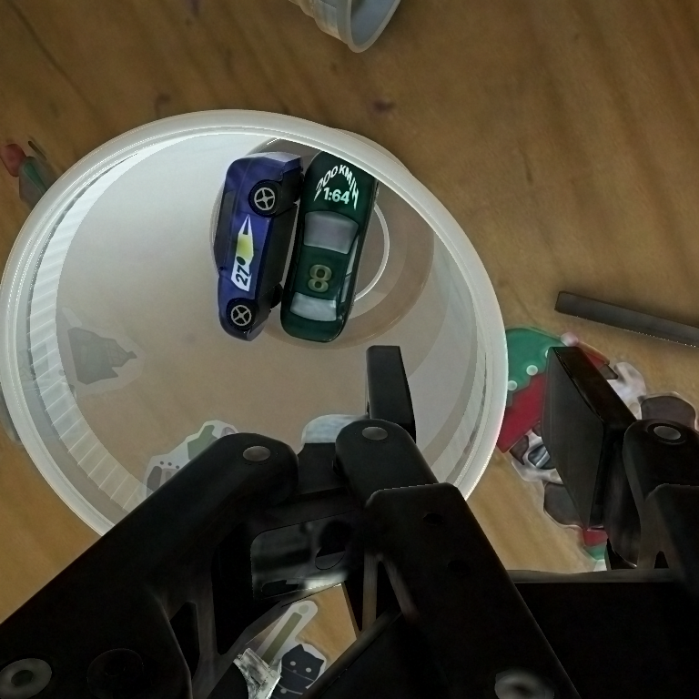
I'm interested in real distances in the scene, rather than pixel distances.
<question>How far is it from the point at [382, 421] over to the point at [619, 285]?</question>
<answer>0.204 meters</answer>
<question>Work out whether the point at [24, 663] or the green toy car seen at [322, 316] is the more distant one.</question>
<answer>the green toy car seen at [322, 316]</answer>
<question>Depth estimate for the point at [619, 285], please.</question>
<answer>0.303 meters</answer>
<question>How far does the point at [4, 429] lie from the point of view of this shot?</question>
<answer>0.351 meters</answer>
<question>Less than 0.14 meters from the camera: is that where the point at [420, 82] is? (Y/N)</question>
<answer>N</answer>
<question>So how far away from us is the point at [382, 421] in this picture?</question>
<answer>0.127 meters</answer>
